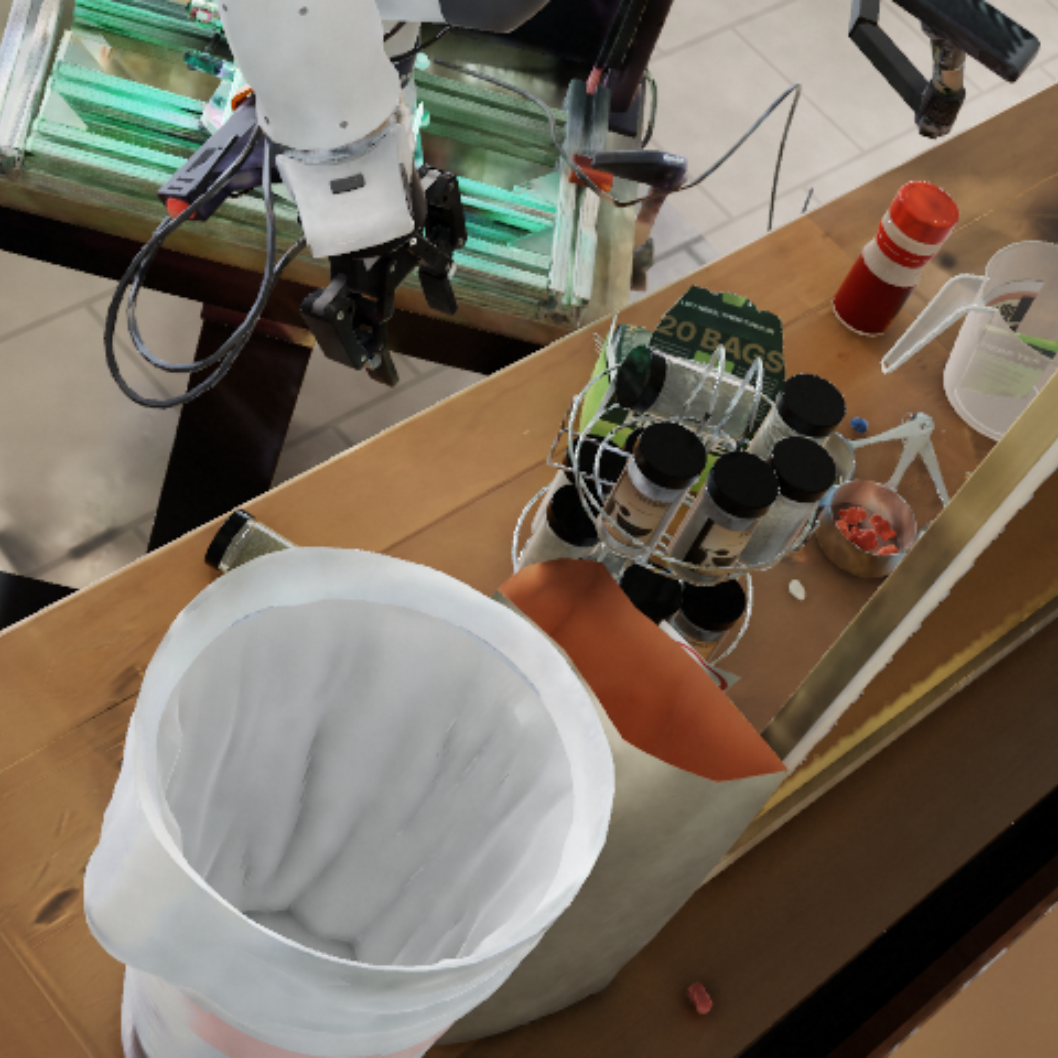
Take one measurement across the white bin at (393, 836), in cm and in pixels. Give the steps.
Real size ~ 24.6 cm
Edge pixels: (110, 802), (612, 802)
Apparent size = 612 - 110 = 502 px
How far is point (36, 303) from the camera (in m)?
2.771
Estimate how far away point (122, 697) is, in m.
1.444
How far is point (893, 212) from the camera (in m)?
1.771
